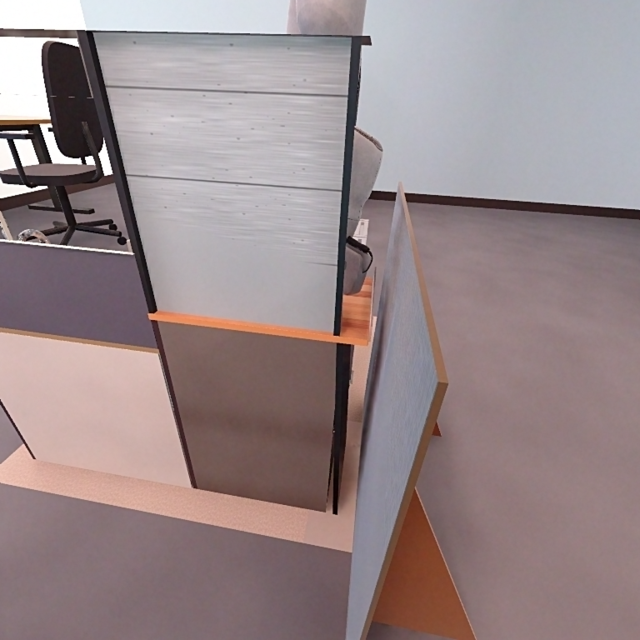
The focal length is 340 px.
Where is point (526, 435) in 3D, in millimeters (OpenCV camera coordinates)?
(640, 358, 1067)

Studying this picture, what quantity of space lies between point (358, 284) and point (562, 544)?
783 millimetres

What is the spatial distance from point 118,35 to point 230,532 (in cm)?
91.1

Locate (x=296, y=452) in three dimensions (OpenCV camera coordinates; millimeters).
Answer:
(-51, 283, 739)

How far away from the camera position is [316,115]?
42.3cm

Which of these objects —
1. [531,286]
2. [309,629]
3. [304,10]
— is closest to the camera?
[304,10]

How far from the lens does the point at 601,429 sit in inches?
43.31

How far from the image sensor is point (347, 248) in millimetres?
600

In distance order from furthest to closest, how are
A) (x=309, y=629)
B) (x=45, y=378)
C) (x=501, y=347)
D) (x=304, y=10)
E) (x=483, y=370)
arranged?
(x=501, y=347)
(x=483, y=370)
(x=45, y=378)
(x=309, y=629)
(x=304, y=10)

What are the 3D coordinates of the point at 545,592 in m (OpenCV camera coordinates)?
(0.467, 0.564, 0.714)

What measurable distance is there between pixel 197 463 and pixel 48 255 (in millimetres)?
536

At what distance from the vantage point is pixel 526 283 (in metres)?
2.064

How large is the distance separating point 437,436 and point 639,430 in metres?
0.667

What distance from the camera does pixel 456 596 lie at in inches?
22.14

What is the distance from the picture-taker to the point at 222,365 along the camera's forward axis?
645 mm

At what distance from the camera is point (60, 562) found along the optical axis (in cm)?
72.5

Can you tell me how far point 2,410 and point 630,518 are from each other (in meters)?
1.784

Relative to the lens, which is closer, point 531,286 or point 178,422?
point 178,422

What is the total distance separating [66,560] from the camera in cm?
72.8

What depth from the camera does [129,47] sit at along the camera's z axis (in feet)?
1.377

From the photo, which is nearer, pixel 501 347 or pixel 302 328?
pixel 302 328

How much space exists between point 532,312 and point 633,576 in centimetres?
123.4
